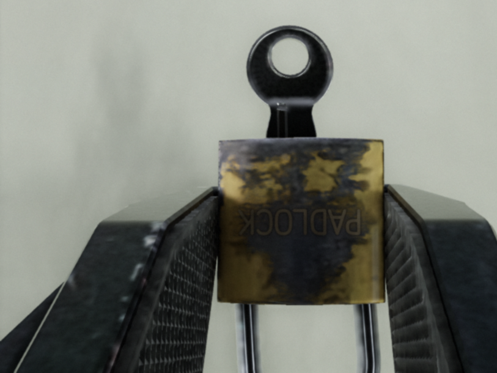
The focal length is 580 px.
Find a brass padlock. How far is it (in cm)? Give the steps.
Pixel: (305, 191)
Opposite edges: (301, 26), (301, 305)
Span in the image = 305 - 26 = 279 px
Physical span: about 4.1 cm
Depth = focal length * physical span / span in the image = 580 * 4.1 / 279 = 8.5 cm
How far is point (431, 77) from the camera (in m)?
0.15
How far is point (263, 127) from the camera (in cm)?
14.0
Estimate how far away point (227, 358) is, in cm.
12.8
